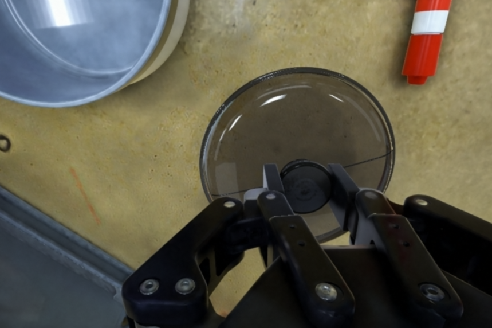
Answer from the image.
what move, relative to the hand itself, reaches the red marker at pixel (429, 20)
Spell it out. Seventy millimetres right, eighty-six millimetres up, twenty-six millimetres forward
